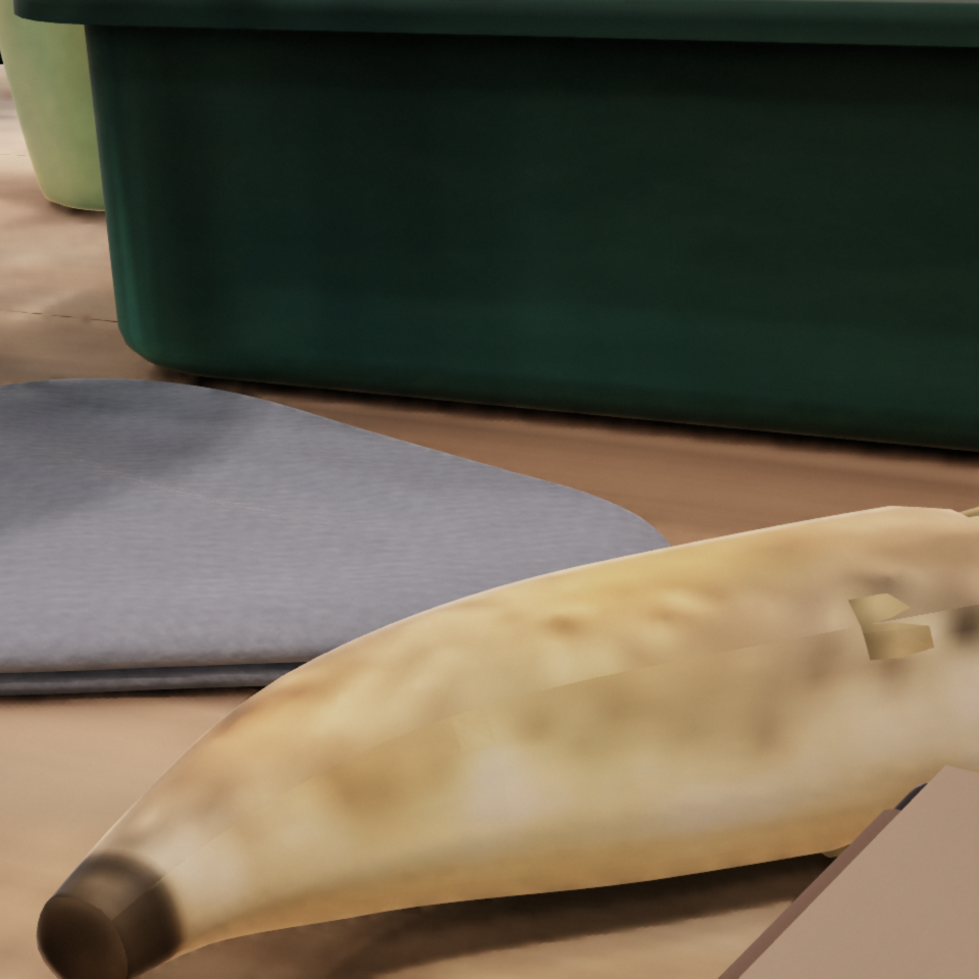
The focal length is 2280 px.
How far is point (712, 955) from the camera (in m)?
0.230
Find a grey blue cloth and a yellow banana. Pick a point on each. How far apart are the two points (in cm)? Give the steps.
Grey blue cloth: at (202, 550), depth ≈ 31.9 cm
Yellow banana: at (734, 743), depth ≈ 22.7 cm
Gap in the image plane ≈ 6.0 cm
Depth gap = 31.9 - 22.7 = 9.2 cm
Distance = √(gap in the image plane² + depth gap²) = √(6.0² + 9.2²) = 11.0 cm
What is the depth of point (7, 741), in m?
0.284
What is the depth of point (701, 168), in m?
0.367
